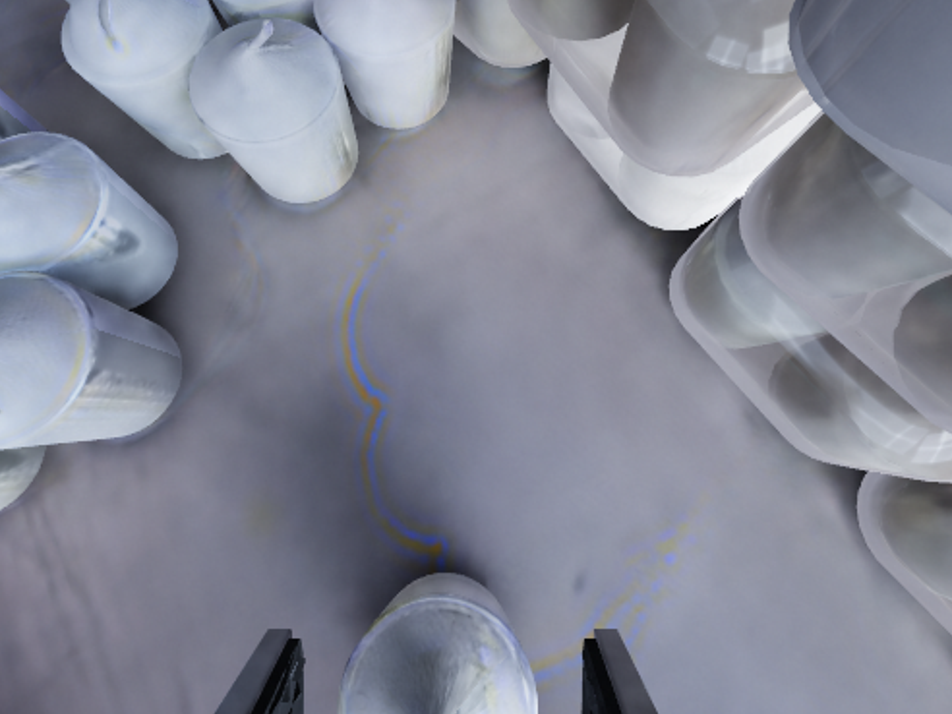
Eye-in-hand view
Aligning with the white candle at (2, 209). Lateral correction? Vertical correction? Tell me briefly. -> I'd say 98 mm to the left and 86 mm up.
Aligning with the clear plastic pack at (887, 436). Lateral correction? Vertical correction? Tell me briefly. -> I'd say 93 mm to the right and 38 mm up.
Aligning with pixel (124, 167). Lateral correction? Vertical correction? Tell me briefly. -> I'd say 110 mm to the left and 107 mm up.
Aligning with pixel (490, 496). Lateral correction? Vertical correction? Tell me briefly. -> I'd say 10 mm to the right and 11 mm up.
